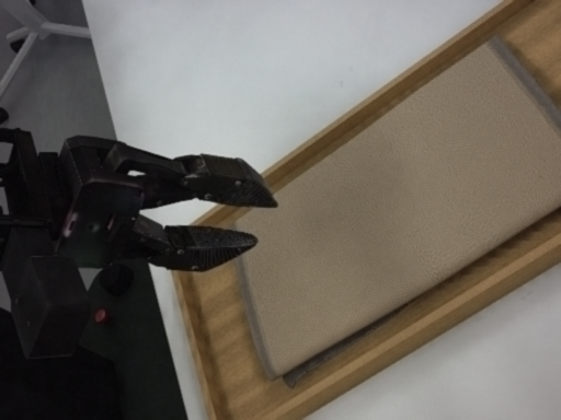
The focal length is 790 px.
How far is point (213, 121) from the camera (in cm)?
96.5
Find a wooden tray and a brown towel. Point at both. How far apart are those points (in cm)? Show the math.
Wooden tray: at (199, 364), depth ≈ 75.9 cm
Brown towel: at (377, 251), depth ≈ 69.9 cm
Difference in the image plane ≈ 19.8 cm
Depth difference = 75.9 - 69.9 = 6.0 cm
Total distance = √(difference in the image plane² + depth difference²) = √(19.8² + 6.0²) = 20.7 cm
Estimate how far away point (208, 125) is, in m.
0.97
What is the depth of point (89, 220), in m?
0.54
